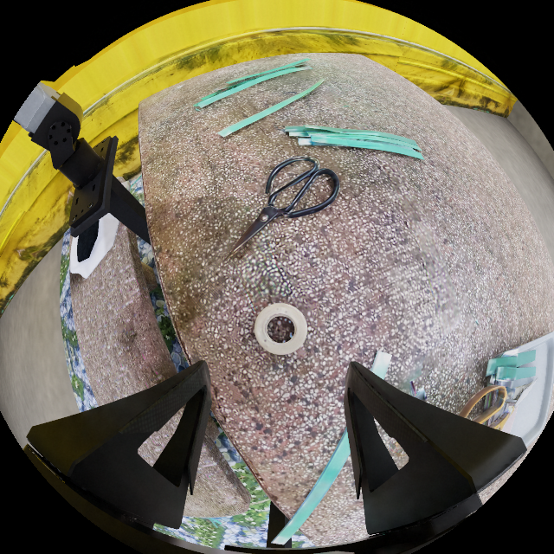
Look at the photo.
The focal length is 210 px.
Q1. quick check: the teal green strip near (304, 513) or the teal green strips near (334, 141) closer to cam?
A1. the teal green strip

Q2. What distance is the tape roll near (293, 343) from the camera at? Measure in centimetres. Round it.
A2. 16 cm

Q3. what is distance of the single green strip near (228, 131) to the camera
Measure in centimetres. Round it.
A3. 24 cm

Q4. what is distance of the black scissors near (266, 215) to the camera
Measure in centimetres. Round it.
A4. 21 cm

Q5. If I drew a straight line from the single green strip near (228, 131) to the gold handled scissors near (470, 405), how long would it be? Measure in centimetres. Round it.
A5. 46 cm

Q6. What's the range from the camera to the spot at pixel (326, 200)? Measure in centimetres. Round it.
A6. 21 cm

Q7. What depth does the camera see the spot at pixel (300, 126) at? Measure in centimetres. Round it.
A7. 25 cm

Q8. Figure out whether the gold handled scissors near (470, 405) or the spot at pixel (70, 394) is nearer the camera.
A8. the gold handled scissors near (470, 405)

